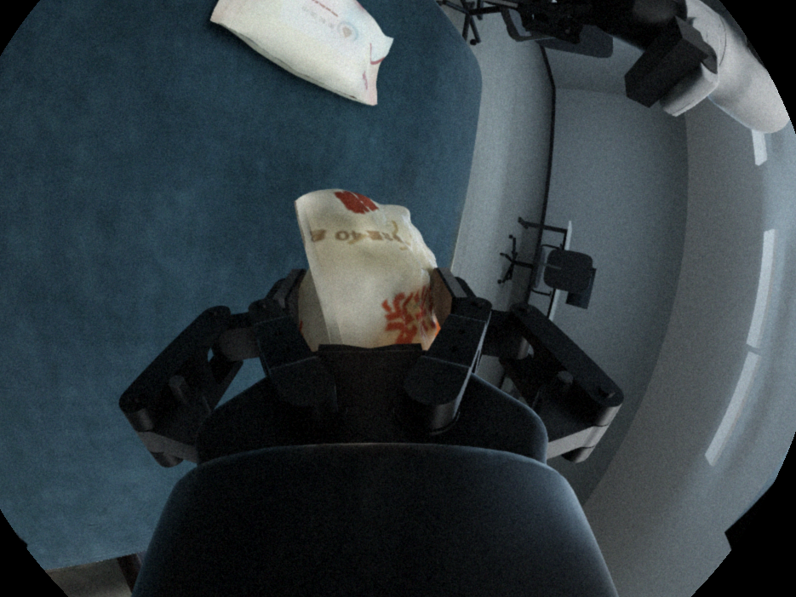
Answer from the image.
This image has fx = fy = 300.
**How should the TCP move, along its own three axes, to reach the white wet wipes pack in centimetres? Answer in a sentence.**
Head 4.7 cm to the left, 17.4 cm up and 9.1 cm forward.

